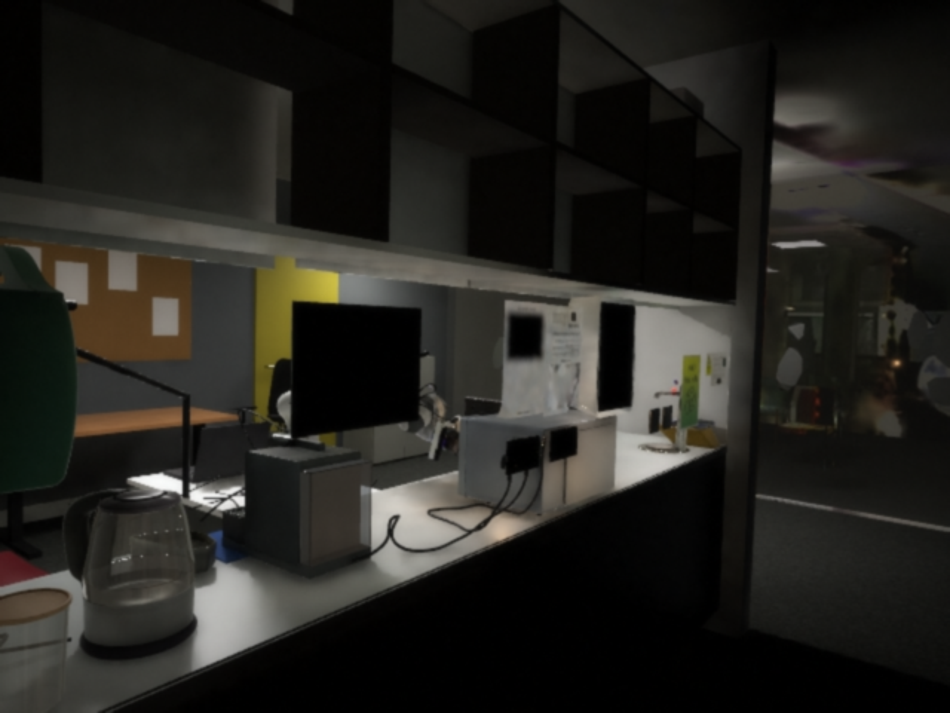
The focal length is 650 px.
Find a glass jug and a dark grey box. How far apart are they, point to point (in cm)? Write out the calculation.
Glass jug: pixel (147, 588), depth ≈ 100.5 cm
Dark grey box: pixel (324, 499), depth ≈ 133.3 cm
Difference across the image ≈ 20.8 cm
Depth difference = 133.3 − 100.5 = 32.8 cm
Straight-line distance = √(difference across the image² + depth difference²) = √(20.8² + 32.8²) = 38.8 cm
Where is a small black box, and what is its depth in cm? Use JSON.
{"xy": [561, 446], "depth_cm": 179.3}
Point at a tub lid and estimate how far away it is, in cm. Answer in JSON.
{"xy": [49, 599], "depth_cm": 89.2}
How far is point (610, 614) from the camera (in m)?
2.117
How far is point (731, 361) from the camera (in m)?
3.037
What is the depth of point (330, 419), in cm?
114.4
